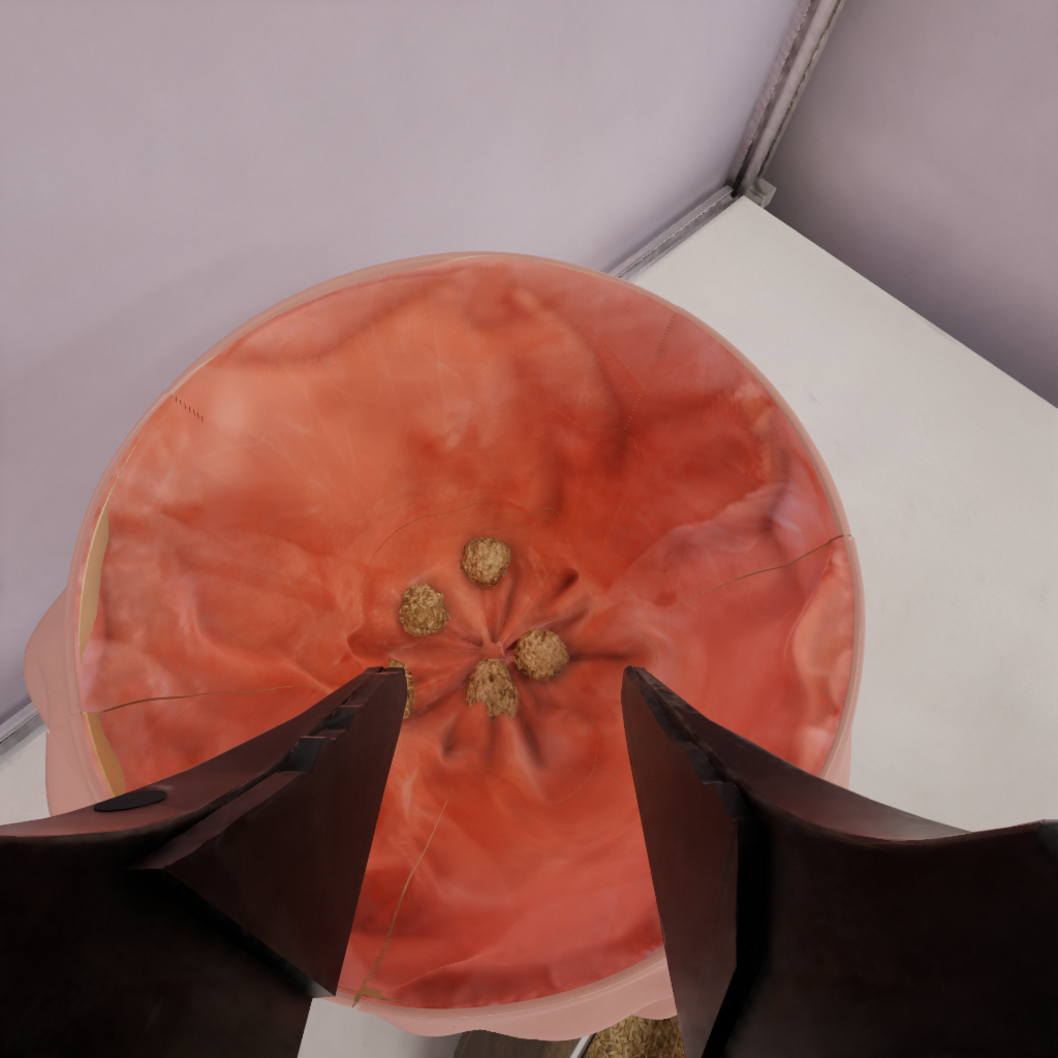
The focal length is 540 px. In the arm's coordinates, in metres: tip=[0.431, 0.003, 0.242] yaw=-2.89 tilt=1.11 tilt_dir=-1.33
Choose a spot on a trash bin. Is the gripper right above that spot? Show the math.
Trash bin: at (94, 587)
Going straight down, the gripper lands at: (502, 709)
Gap right in the picture ≈ -0.122 m
Gap up in the picture ≈ 0.023 m
Picture right, in the arm's axes = (cos(yaw), sin(yaw)) = (cos(-2.89), sin(-2.89)) = (-0.969, -0.249)
Picture up, in the arm's axes = (-sin(yaw), cos(yaw)) = (0.249, -0.969)
Move = gap right * picture right + gap up * picture up = -0.122 * (-0.969, -0.249) + 0.023 * (0.249, -0.969) = (0.124, 0.008) m
Goal = tip + move = (0.431, 0.003) + (0.124, 0.008) = (0.555, 0.011) m
Distance to move = sqrt(0.124^2 + 0.008^2) = 0.124 m
Lined up (within 0.02 m)? 0.124 >= 0.02, so no
